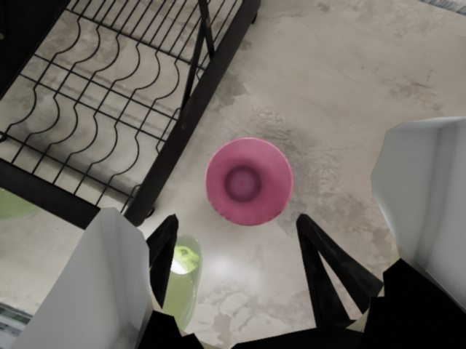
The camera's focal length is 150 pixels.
- Robot self-check: advance 90 mm in gripper direction; still short of the black dish rack located at (x=14, y=43)?
- yes
- Should the end effector go left or right so it's aligned with the black dish rack located at (x=14, y=43)? Tell me briefly.
- The black dish rack located at (x=14, y=43)? left.
- aim check on the opaque pink cup located at (x=253, y=177), tolerance 40 mm
- no
- I need to center on the point at (x=243, y=264). Shift left or right? Tell me briefly.
- Right, I think.
- Which of the point at (x=286, y=251) or the point at (x=2, y=6) is nearest the gripper's fingertips? Answer in a sentence.
- That's the point at (x=286, y=251).
